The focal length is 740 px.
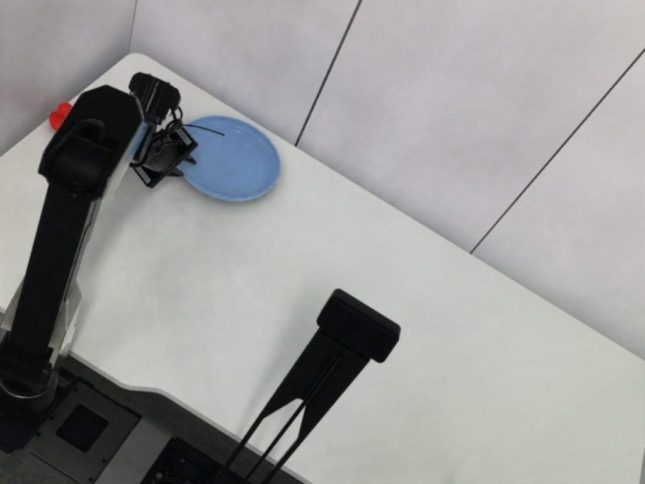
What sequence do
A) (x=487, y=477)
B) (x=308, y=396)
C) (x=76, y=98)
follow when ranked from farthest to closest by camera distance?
(x=76, y=98) > (x=487, y=477) > (x=308, y=396)

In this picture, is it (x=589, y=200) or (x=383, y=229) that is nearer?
(x=589, y=200)

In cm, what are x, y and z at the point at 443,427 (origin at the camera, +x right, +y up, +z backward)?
(19.4, -29.8, -118.6)

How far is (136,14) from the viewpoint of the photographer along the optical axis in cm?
142.2

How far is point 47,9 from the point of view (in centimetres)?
111.3

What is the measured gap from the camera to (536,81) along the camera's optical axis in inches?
45.11

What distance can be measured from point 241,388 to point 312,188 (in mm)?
443

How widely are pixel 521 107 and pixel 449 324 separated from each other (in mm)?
396

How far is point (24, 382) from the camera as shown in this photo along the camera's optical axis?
3.209ft

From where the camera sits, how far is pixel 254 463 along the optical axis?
6.031ft

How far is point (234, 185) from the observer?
4.362 feet

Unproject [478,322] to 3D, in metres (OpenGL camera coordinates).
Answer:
(0.283, -0.146, -1.338)

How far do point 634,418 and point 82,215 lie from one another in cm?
102.7

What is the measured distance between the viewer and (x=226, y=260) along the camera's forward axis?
1.235 m

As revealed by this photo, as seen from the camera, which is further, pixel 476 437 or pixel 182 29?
pixel 182 29

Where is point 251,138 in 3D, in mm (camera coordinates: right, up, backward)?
(-135, 196, -1402)

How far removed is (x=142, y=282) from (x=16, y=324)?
0.250 m

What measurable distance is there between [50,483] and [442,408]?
3.159 feet

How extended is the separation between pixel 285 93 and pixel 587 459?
83.6cm

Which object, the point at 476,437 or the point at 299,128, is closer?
the point at 476,437

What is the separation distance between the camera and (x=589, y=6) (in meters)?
1.038

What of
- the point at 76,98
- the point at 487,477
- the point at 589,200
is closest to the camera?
the point at 487,477

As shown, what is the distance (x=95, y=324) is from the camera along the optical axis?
109.2 centimetres
